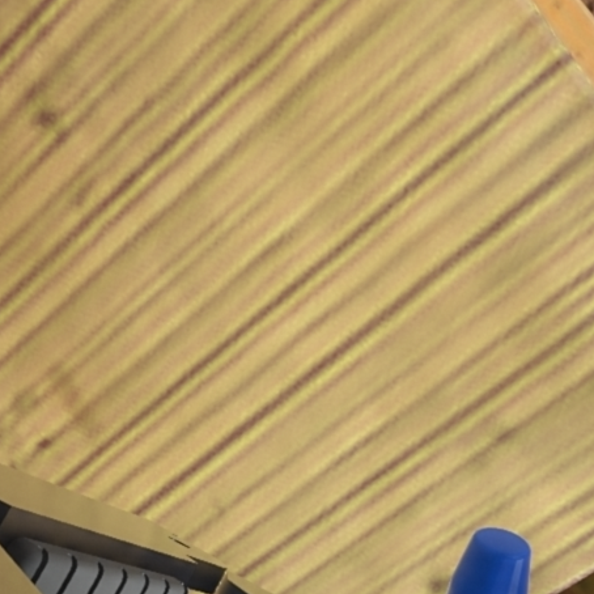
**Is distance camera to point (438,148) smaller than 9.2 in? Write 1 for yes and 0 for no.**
1

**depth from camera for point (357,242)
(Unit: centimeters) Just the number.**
13.5

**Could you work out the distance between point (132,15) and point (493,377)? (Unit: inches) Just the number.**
2.9

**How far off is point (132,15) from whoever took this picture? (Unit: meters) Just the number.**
0.139

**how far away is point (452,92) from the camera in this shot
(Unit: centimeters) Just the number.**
12.9

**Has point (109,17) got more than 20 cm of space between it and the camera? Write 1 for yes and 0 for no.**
0

